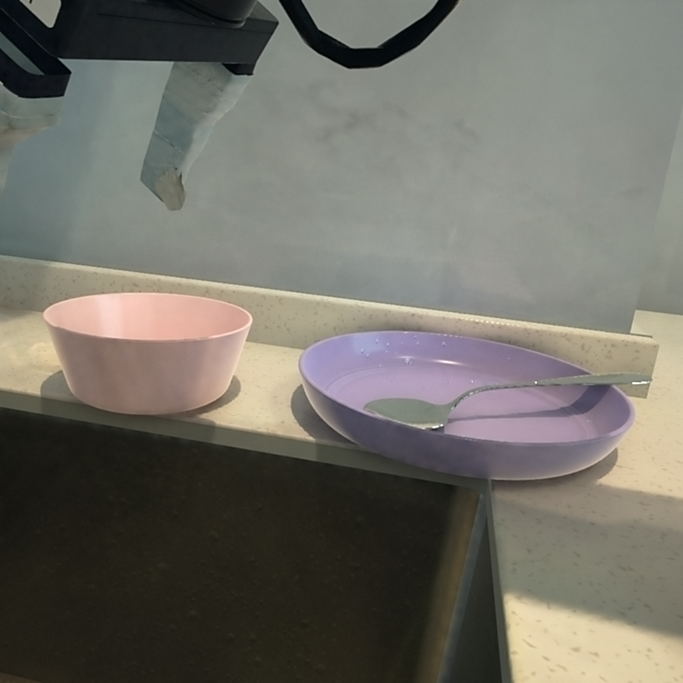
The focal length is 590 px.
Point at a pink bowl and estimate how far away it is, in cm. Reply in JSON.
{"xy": [200, 339], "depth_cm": 31.1}
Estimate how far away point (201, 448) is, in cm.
33.9
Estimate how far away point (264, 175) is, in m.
0.47
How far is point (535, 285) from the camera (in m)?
0.46
